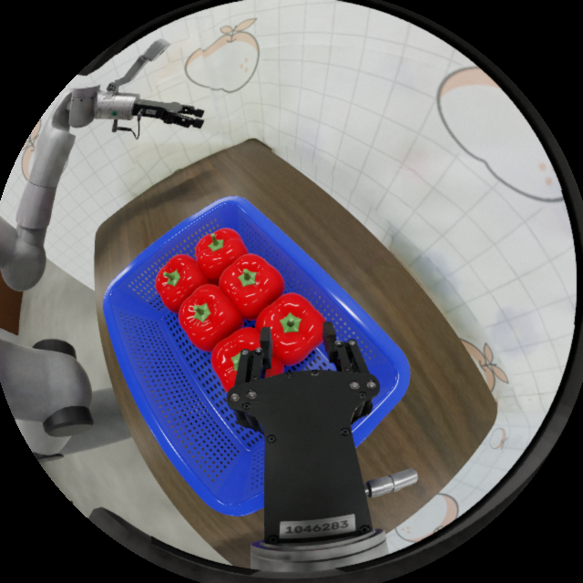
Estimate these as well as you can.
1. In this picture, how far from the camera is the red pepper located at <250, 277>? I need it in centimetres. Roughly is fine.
24 cm
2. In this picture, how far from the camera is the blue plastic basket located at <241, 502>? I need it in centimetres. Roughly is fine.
13 cm
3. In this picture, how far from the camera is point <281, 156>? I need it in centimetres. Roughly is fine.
55 cm
